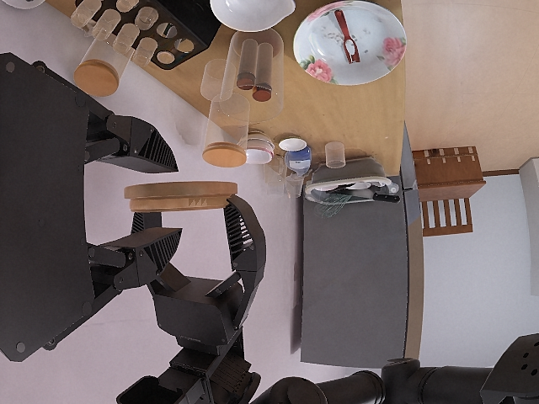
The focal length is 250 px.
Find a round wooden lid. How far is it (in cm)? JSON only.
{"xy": [138, 194], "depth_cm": 15.8}
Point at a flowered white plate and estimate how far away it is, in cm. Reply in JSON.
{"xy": [375, 50], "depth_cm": 37.3}
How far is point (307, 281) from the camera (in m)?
1.109
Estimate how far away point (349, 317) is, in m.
0.977
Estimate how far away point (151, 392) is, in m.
0.156
